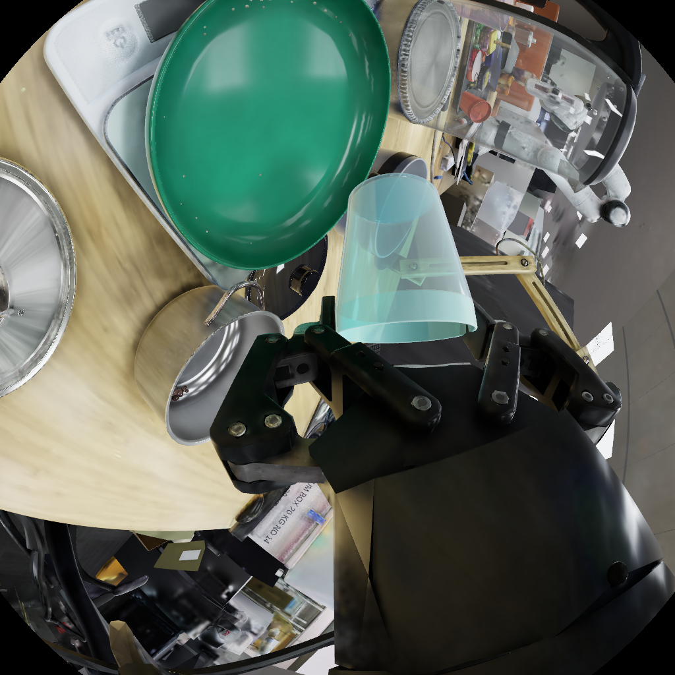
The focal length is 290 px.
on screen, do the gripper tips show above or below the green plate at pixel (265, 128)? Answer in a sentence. The gripper tips appear below the green plate at pixel (265, 128) in the photo.
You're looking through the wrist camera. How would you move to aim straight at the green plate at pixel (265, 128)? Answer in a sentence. You point straight at the green plate at pixel (265, 128) after moving 0.076 metres left and 0.104 metres up.
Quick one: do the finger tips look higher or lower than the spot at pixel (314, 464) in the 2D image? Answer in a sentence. The finger tips are higher in the 2D image.
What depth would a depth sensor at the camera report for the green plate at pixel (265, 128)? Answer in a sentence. The distance from the camera to the green plate at pixel (265, 128) is 0.132 metres.
